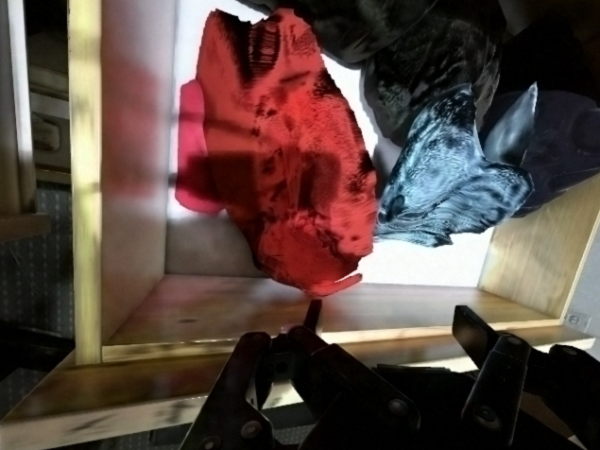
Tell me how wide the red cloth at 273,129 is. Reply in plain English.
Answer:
The width of the red cloth at 273,129 is 15.8 centimeters.
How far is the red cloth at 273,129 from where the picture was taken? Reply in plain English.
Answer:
The red cloth at 273,129 is at a depth of 22.2 centimeters.
